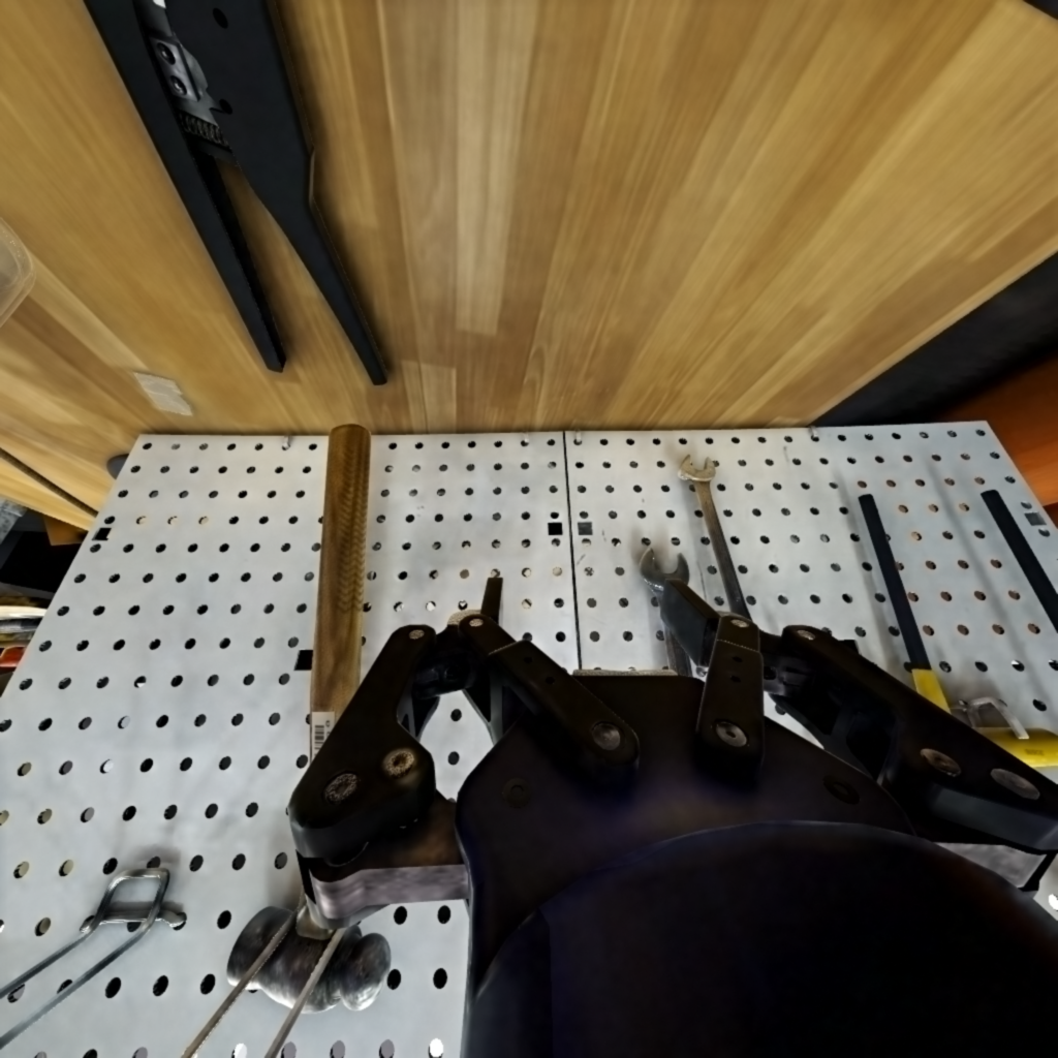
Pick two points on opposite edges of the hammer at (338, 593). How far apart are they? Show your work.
Real size ≈ 2.7 cm
Opposite edges: (317, 592), (363, 595)
Size in the image = sqrt((363 - 317)^2 + (595 - 592)^2) = 46 px
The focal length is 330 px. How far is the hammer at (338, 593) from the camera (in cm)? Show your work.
Distance = focal length * real size / size in the image = 330 * 2.7 / 46 = 19.4 cm
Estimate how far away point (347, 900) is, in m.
0.06
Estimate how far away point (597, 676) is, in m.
0.09
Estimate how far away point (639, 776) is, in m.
0.06
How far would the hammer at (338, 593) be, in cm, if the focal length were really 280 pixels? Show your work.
Distance = focal length * real size / size in the image = 280 * 2.7 / 46 = 16.4 cm
